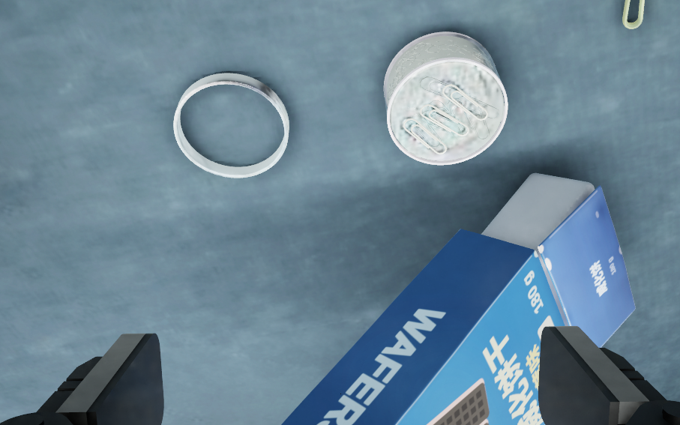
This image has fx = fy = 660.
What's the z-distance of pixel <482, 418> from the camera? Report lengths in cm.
31.5

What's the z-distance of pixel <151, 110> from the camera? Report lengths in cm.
35.2

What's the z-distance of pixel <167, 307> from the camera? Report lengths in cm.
45.1

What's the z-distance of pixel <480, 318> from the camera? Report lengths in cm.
30.3

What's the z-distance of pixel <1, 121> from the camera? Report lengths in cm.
35.6

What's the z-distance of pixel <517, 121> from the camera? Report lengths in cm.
35.7

